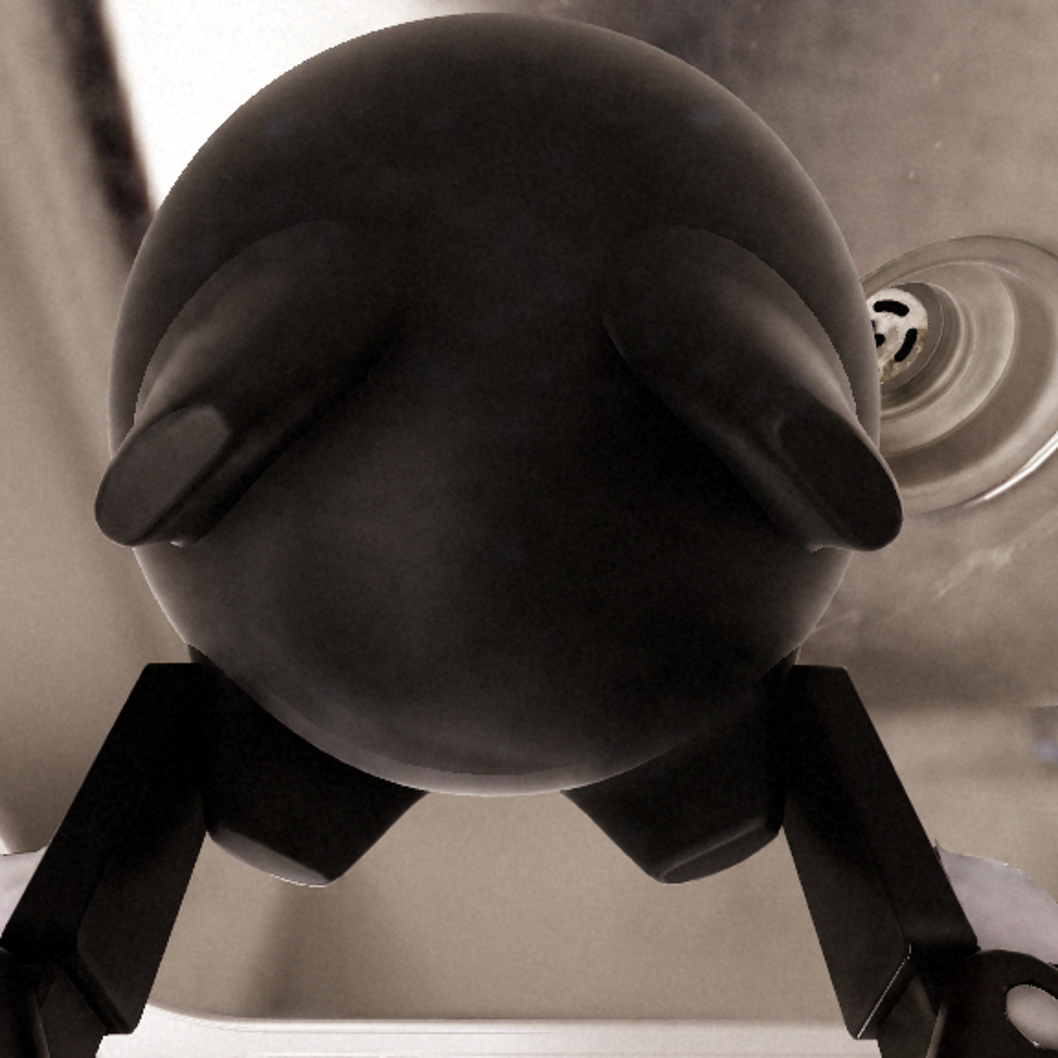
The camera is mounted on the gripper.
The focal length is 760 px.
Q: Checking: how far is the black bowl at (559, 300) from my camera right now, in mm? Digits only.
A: 74
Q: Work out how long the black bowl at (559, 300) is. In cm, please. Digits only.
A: 9.5
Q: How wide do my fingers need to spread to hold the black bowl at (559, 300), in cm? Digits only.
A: 6.5
